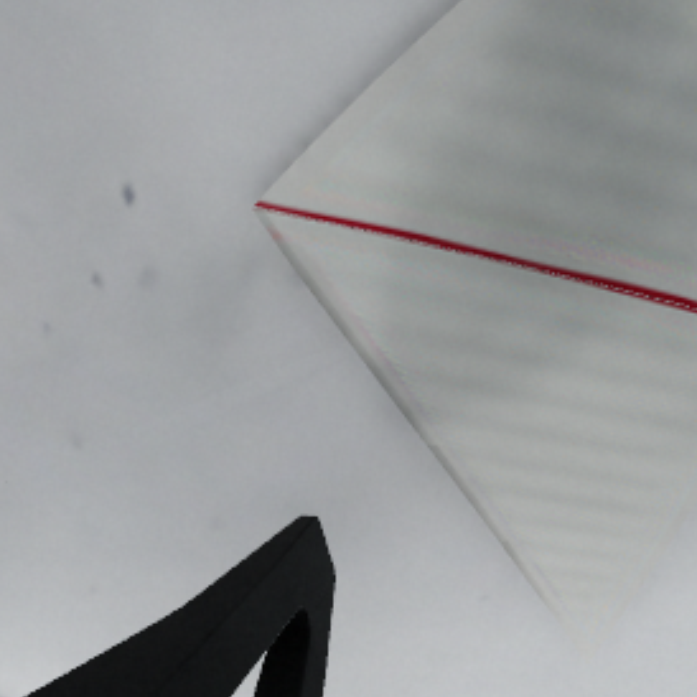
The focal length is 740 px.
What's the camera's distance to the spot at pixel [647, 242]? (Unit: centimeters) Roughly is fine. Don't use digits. ten centimetres
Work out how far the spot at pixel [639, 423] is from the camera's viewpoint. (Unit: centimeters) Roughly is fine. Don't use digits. twelve centimetres
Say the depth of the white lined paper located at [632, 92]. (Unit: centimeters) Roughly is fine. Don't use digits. nine centimetres
